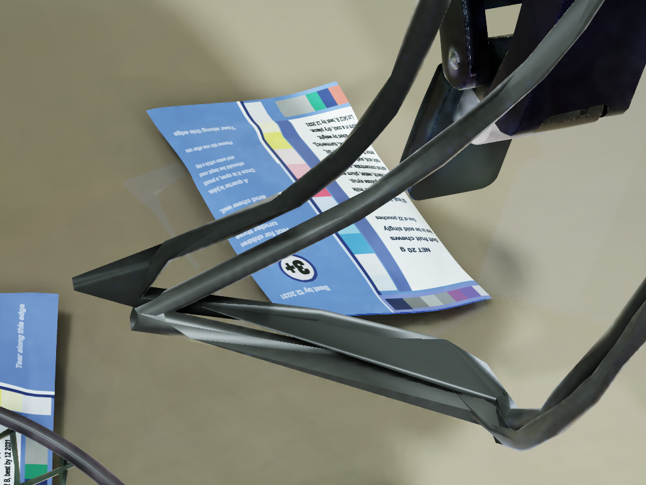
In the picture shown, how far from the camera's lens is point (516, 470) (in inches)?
30.63

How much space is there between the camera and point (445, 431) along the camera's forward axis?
0.78 meters

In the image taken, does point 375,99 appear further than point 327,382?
No

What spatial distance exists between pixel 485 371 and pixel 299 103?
0.880 ft

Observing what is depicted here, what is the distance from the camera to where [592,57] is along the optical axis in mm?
626

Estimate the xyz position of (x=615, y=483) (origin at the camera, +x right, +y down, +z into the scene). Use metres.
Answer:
(0.074, 0.061, 0.785)

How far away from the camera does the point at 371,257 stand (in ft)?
2.63

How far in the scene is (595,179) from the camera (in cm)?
86.2

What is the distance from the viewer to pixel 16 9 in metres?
0.84

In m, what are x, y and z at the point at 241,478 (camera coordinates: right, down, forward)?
(-0.020, 0.057, 0.751)

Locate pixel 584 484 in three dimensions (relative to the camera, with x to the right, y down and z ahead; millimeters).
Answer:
(66, 61, 781)

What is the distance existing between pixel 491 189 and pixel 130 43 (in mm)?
105

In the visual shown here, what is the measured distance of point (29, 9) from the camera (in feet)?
2.77

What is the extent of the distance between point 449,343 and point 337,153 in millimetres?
56

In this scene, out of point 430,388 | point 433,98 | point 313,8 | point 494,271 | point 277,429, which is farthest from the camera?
point 313,8

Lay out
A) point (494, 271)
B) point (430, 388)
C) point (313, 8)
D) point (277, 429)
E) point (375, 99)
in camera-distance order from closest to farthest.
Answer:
point (375, 99) → point (430, 388) → point (277, 429) → point (494, 271) → point (313, 8)

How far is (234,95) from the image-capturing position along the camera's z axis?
844 millimetres

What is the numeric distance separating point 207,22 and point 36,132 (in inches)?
2.84

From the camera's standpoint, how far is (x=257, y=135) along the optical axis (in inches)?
32.40

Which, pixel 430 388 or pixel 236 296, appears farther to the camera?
pixel 236 296

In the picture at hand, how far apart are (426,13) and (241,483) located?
0.25m

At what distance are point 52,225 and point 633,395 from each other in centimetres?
15.7

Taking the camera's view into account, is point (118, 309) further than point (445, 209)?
No
